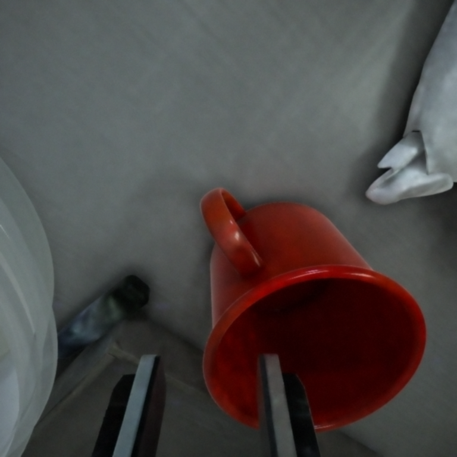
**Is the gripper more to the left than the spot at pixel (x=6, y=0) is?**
No

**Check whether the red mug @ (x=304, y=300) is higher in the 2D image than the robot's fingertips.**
Yes

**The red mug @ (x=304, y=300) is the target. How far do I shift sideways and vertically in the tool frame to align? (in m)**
Right: 0.056 m, down: 0.042 m

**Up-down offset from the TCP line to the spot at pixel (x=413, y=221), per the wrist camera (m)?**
Up: 0.011 m

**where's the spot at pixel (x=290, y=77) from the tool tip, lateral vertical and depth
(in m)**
Right: 0.035 m, up: 0.091 m, forward: 0.094 m

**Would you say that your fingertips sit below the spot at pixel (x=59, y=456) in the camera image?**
No

